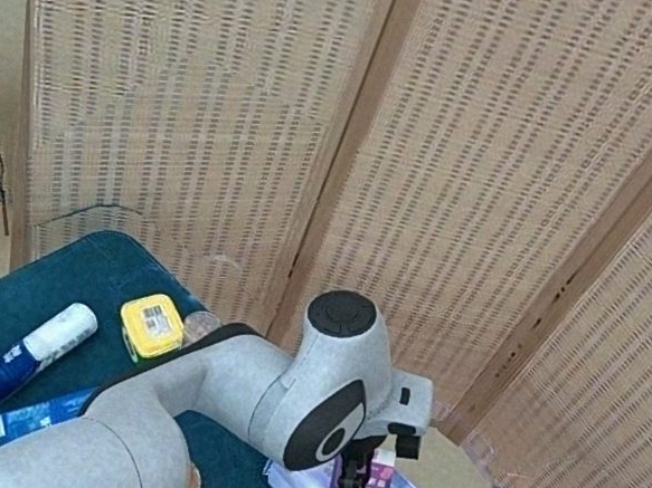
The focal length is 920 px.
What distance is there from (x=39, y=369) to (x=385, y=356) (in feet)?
1.819

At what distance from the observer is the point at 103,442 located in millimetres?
679

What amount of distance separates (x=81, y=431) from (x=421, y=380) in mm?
443

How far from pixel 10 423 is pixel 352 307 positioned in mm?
534

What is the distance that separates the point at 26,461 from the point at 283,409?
290mm

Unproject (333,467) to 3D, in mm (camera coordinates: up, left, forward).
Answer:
(-287, -11, 1178)

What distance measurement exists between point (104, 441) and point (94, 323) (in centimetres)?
65.6

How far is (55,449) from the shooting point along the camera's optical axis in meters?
0.656

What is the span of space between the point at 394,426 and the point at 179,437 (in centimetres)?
32.1

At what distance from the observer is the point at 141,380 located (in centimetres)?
82.4

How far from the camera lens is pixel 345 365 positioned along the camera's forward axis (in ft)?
2.935

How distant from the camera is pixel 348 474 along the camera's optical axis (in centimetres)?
105.0

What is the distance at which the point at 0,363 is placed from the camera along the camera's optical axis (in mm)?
1237

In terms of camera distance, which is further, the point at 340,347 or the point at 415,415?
the point at 415,415

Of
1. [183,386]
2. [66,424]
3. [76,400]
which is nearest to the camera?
[66,424]

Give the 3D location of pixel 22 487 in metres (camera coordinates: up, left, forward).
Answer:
(-0.160, 0.198, 0.622)

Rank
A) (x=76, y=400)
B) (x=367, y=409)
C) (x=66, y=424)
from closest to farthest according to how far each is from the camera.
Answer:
(x=66, y=424) → (x=367, y=409) → (x=76, y=400)

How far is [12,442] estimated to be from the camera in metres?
0.666

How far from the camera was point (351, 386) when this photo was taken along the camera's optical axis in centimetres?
90.3

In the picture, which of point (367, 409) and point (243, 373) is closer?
point (243, 373)

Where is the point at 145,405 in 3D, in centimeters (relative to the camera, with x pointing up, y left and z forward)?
(-13.2, 14.5, 75.7)

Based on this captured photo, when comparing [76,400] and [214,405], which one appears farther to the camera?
[76,400]

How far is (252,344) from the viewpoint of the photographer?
0.936 meters
